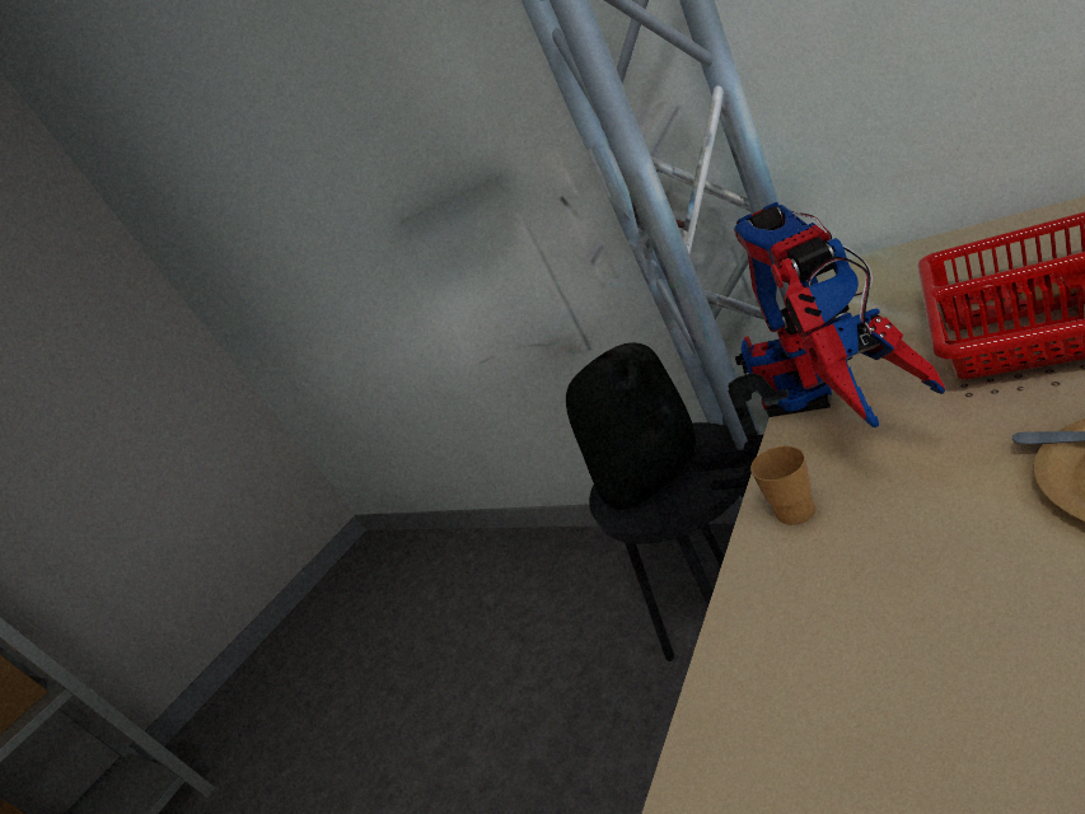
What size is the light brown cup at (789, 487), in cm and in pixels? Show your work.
Actual span ≈ 8.0 cm
Edge pixels: (770, 449), (806, 520)
Span in pixels = sqrt((806 - 770)^2 + (520 - 449)^2) = 80 px
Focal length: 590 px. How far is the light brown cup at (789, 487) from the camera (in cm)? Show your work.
Depth = focal length * actual span / span in pixels = 590 * 8.0 / 80 = 59.0 cm
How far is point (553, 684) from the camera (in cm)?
153.2
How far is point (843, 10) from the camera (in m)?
0.958
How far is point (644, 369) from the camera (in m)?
1.020
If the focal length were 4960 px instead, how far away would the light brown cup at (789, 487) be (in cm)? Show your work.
Depth = focal length * actual span / span in pixels = 4960 * 8.0 / 80 = 496.0 cm
